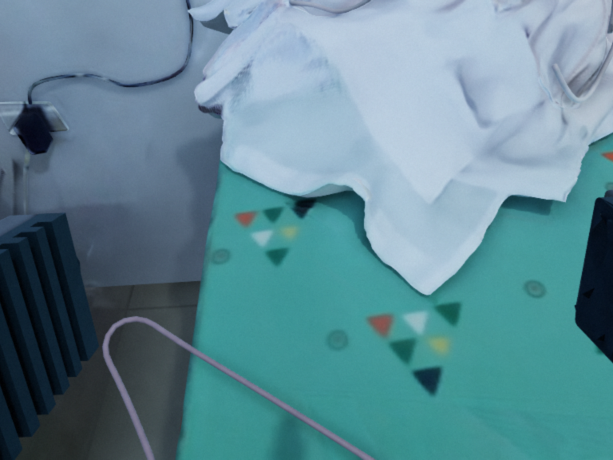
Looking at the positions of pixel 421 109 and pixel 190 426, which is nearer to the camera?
pixel 190 426

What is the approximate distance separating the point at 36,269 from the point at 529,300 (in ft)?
0.999

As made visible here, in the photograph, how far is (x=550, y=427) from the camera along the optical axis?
0.827ft

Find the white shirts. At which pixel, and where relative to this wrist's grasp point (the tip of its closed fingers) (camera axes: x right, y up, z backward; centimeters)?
(314, 5), offset (0.4, 19.9, -32.5)

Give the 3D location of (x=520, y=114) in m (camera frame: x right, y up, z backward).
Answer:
(0.167, 0.090, -0.359)

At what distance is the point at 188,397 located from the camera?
0.925 ft

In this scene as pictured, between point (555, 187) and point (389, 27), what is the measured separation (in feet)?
0.584

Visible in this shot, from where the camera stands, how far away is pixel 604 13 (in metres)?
0.353

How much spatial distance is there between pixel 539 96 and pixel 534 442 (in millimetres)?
252

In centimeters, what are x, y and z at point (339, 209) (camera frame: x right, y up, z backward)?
(2.6, 1.6, -36.9)

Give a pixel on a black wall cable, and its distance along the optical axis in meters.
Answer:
(184, 65), 0.835 meters

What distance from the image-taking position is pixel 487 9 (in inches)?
13.36

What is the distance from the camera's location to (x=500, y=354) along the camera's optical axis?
281mm

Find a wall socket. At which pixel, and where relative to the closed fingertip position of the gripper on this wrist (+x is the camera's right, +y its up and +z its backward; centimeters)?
(50, 113), offset (-49.3, 23.1, -83.9)

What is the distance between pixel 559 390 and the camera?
265 mm

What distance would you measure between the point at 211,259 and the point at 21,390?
0.289 m

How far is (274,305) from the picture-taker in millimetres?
317

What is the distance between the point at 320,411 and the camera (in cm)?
26.9

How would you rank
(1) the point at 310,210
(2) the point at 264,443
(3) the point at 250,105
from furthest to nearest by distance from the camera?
(3) the point at 250,105, (1) the point at 310,210, (2) the point at 264,443

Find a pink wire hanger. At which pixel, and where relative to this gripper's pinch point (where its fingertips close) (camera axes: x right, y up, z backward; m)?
(106, 354), offset (-0.130, -0.072, -0.226)

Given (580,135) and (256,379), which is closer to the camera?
(256,379)

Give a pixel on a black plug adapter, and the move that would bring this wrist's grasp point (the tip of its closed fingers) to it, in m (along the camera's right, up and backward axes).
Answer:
(42,139), offset (-0.516, 0.183, -0.855)
